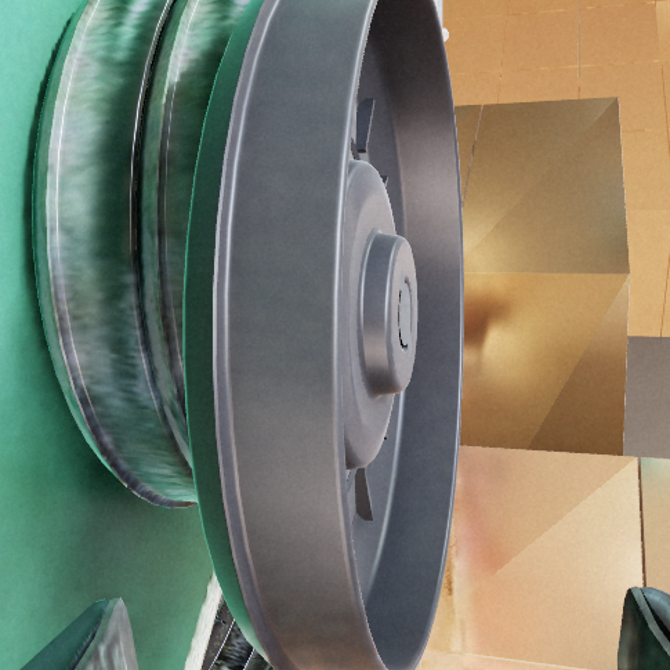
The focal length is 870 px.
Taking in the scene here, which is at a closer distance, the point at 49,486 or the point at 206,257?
the point at 206,257

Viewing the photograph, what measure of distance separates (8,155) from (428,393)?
127mm

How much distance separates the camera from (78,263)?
15.7 centimetres

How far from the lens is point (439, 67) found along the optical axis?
0.20 m

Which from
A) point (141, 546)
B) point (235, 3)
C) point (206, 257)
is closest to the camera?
point (206, 257)

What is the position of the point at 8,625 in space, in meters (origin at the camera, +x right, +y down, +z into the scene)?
(-0.061, 0.054, 0.164)

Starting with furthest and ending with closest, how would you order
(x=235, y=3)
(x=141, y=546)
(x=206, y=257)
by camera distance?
(x=141, y=546)
(x=235, y=3)
(x=206, y=257)

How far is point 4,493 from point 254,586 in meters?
0.06

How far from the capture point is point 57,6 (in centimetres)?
17.1

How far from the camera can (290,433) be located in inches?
4.41

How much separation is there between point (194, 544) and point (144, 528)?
0.104 feet

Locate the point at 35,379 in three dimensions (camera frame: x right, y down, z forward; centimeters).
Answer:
(-5.9, 0.9, 16.9)

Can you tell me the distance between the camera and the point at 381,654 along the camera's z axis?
172 millimetres

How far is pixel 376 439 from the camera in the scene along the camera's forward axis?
0.18 m

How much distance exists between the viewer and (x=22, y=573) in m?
0.17

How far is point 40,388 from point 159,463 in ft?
0.09

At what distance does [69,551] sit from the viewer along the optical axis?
183 millimetres

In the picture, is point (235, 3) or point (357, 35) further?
point (235, 3)

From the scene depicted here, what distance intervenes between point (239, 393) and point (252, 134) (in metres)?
0.04

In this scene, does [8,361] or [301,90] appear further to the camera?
[8,361]

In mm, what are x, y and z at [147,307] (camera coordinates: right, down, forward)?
(-34, -5, 154)

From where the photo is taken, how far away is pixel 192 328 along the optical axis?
4.49 inches
